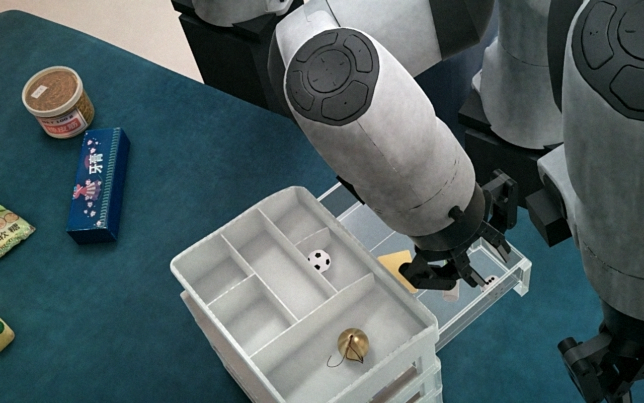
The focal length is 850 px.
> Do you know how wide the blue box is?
roughly 2.6 inches
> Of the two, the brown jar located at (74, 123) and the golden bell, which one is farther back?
The brown jar.
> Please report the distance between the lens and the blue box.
Somewhere near 43.3 inches.
